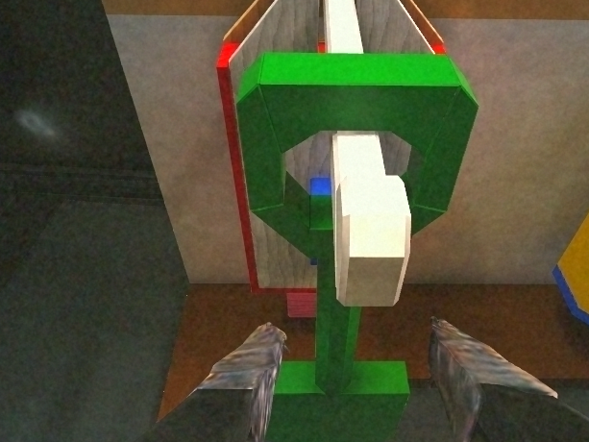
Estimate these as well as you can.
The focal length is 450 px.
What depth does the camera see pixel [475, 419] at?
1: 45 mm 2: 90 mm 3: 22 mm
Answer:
2
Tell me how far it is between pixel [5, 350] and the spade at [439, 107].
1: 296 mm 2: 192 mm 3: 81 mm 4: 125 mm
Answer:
1
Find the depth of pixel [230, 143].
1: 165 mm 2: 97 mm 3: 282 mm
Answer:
1
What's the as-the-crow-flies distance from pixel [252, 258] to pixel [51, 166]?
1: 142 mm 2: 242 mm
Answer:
2
